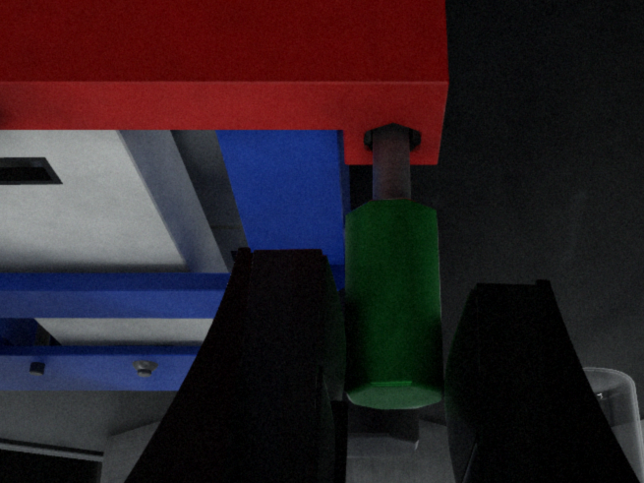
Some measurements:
depth reading for point (x=472, y=139) (inches): 8.8
estimated 3D distance, the green cylinder @ (x=391, y=236) to point (x=280, y=0) (inches): 1.6
depth of the green cylinder @ (x=391, y=236) (inches): 5.0
point (x=16, y=330) distance from lens (inches): 10.1
range point (x=411, y=323) to point (x=294, y=196) (inches): 2.1
farther of point (x=294, y=196) and point (x=530, y=137): point (x=530, y=137)
more remote of point (x=257, y=220) and point (x=411, y=323): point (x=257, y=220)
